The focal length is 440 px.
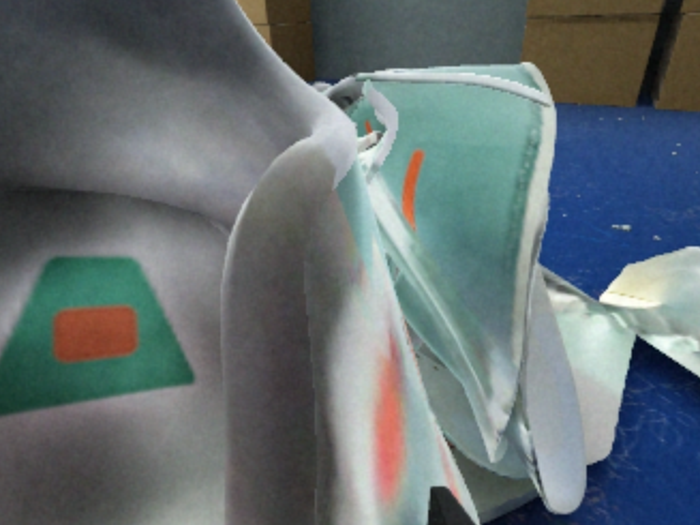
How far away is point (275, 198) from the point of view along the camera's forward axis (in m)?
0.048

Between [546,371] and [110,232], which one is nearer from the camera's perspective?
[110,232]

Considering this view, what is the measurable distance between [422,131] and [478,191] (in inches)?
1.64

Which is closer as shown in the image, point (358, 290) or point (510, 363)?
point (358, 290)

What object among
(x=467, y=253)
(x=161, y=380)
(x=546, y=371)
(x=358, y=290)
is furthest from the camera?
(x=546, y=371)

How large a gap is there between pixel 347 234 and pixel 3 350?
0.280 feet

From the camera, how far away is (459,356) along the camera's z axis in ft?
0.832

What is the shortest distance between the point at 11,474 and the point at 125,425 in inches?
0.86

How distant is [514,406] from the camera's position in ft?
0.766

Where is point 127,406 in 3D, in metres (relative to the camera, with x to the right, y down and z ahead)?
(-0.053, 0.034, 0.104)

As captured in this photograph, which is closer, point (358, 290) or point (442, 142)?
point (358, 290)

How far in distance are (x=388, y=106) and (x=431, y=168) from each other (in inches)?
1.69

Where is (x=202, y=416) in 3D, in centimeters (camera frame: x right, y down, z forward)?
(-3.8, 4.0, 11.2)

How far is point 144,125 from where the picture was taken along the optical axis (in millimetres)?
108

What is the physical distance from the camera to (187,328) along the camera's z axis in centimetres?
12.0

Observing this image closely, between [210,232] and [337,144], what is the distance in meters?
0.080

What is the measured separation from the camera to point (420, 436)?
0.306ft

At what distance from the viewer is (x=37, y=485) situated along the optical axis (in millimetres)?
90

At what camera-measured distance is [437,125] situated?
0.209 meters

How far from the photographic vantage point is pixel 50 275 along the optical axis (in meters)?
0.107

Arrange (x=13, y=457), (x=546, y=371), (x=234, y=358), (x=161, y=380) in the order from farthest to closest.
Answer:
(x=546, y=371), (x=161, y=380), (x=13, y=457), (x=234, y=358)

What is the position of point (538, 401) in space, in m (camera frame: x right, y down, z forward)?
(0.161, 0.119, 0.371)

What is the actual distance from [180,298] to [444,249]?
0.125 m
